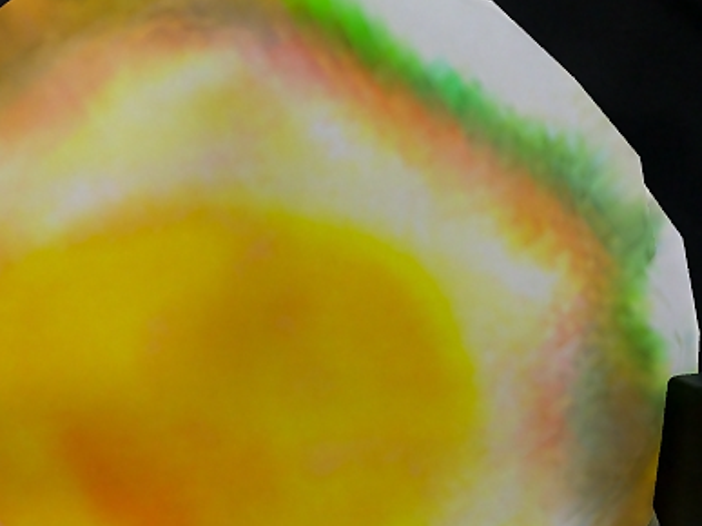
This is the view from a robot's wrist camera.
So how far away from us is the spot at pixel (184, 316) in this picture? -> 9.9 centimetres.
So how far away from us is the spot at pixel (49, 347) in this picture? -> 9.8 centimetres.
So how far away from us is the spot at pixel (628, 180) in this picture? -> 10.6 centimetres.
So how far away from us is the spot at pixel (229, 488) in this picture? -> 10.5 centimetres.
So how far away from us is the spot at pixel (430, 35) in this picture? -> 9.7 centimetres.
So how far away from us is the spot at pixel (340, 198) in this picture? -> 9.9 centimetres.
